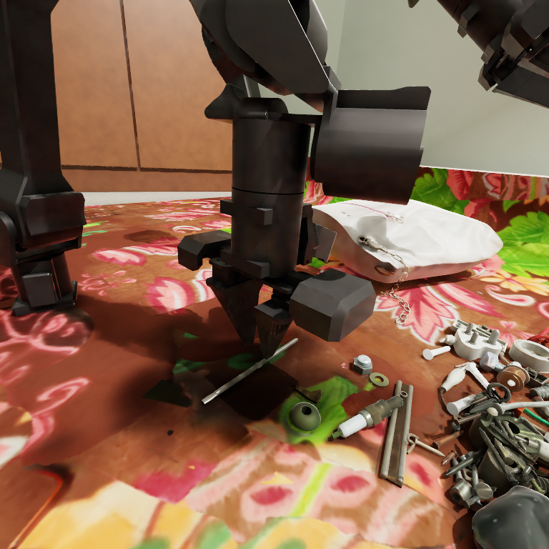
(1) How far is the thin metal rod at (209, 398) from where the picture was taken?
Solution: ~25.1 cm
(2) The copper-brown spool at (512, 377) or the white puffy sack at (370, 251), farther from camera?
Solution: The white puffy sack
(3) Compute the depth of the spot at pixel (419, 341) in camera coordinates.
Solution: ~36.0 cm
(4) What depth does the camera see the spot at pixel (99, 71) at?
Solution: ~108.4 cm
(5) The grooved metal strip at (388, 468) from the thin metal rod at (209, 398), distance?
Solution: ~14.8 cm
